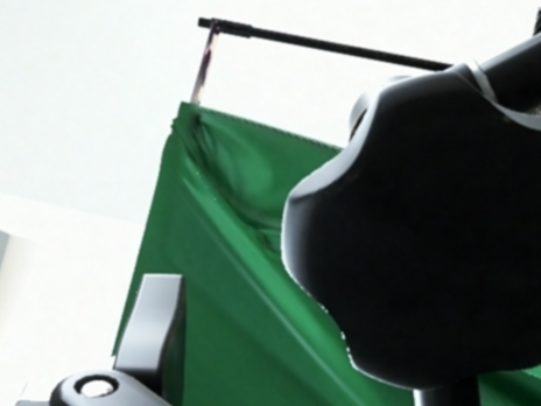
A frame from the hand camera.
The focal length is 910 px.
What is the distance between the camera and the surface at (64, 365)? Measure in mm. -> 128 millimetres
i need the depth for the surface at (491, 350)
Measure in mm. -> 199 millimetres
Is the surface at (337, 303) less than 100 millimetres out from the lens? -> Nope
How far is the surface at (531, 179) away from the surface at (329, 306)? Measure in mm. -> 50 millimetres
